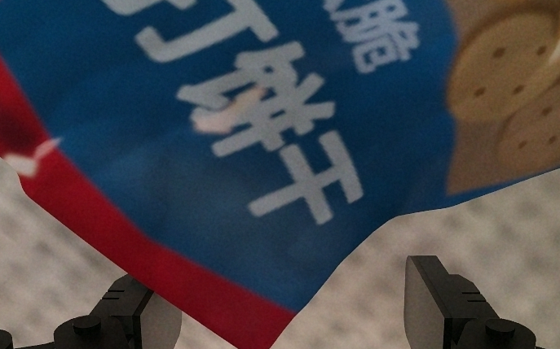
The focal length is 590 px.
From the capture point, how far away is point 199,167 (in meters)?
0.12

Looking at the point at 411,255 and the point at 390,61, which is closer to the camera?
the point at 390,61

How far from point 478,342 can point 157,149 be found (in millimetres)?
70

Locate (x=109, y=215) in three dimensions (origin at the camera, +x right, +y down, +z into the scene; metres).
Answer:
(-0.036, 0.009, 0.124)

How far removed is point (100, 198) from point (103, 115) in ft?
0.06

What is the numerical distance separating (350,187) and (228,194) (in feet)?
0.08

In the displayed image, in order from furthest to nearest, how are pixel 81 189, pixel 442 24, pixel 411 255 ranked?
1. pixel 411 255
2. pixel 81 189
3. pixel 442 24

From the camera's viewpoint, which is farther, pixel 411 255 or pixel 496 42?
pixel 411 255

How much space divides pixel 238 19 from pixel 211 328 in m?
0.07

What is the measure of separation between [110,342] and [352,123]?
60 mm

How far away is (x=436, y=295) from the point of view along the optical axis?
0.406ft

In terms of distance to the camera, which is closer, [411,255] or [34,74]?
[34,74]

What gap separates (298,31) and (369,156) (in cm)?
2.8

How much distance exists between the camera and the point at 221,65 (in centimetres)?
10.8

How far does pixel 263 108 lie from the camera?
0.11 m

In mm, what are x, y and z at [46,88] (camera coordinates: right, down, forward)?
(-48, -18, 121)

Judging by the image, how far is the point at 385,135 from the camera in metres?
0.11

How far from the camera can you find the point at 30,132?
0.406 feet

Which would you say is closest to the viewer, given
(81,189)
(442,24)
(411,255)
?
(442,24)

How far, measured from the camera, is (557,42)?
0.11 meters

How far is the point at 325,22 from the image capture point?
10.5 centimetres

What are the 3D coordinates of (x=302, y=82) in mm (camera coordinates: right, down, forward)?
(4, -17, 108)

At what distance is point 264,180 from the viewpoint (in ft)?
0.38
